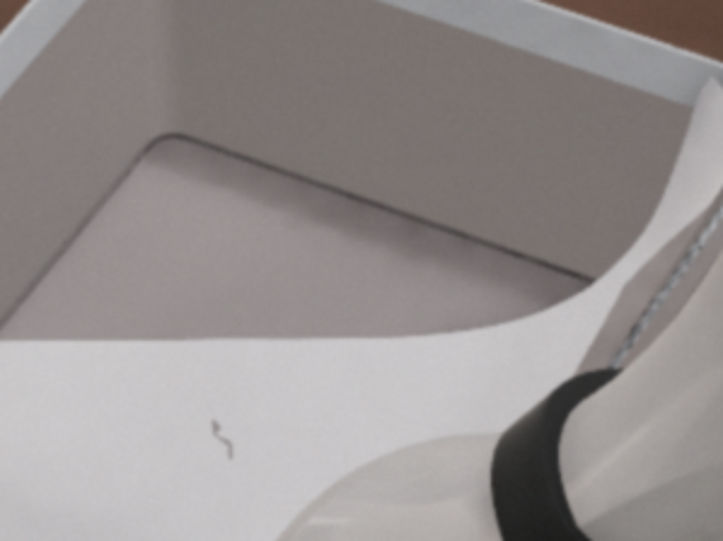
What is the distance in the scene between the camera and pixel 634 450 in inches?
46.72

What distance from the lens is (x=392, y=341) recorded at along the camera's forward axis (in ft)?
6.140

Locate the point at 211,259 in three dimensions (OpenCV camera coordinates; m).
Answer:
(-0.050, -0.004, 1.900)

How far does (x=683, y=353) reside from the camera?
3.892 feet

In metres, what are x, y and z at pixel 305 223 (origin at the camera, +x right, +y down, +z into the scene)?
(-0.019, -0.016, 1.914)

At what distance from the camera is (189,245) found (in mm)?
1906

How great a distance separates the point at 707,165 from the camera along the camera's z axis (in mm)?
1811

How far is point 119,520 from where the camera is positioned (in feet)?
5.936

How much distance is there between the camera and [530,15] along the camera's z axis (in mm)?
1845

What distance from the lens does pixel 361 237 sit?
190.9 centimetres

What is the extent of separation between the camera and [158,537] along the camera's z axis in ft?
5.918

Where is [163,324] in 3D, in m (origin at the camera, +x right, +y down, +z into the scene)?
(-0.065, 0.018, 1.877)
